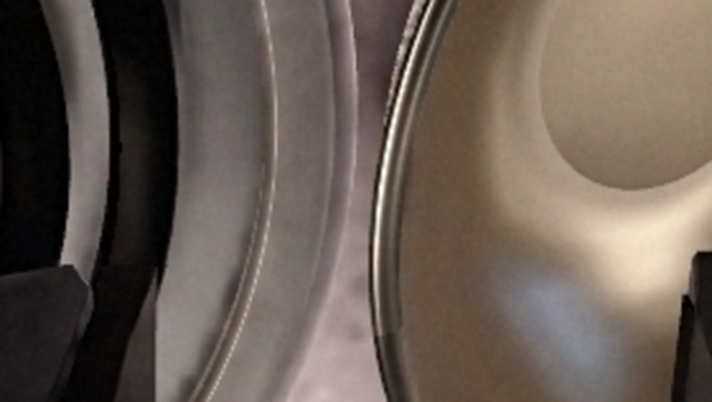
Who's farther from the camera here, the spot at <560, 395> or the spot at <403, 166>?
The spot at <560, 395>
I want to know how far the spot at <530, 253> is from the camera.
13.7cm
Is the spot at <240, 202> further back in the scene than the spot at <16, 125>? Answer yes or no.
Yes
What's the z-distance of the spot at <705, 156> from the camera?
14.4cm
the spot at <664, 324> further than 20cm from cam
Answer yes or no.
No
